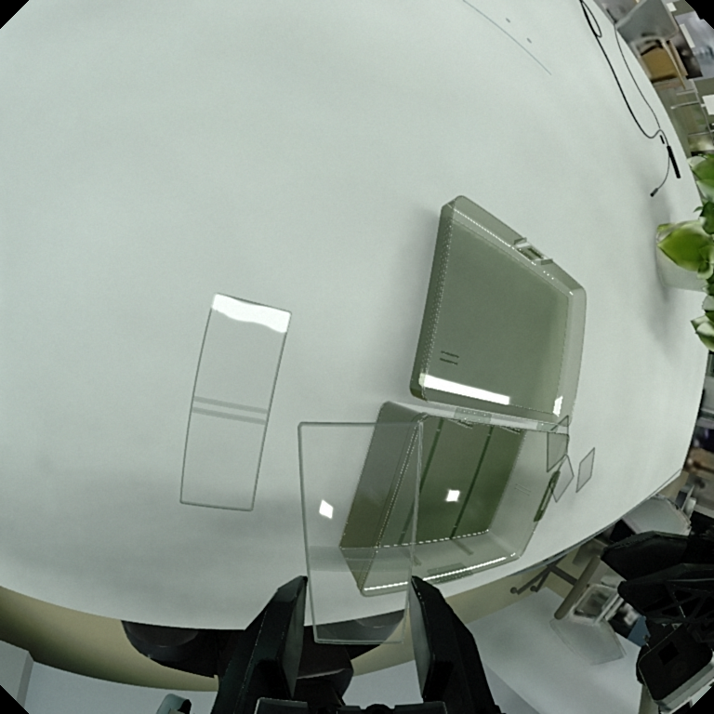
From the wrist cam's point of view, where is the plastic box at (484, 304) relative to the gripper's aim, horizontally and vertically? Use centimeters. No need to be exact.
=> Right 8 cm; up 12 cm
How much more forward travel do the fingers need to be level with the plastic box at (484, 304)? Use centimeters. No need to be exact.
=> Approximately 9 cm
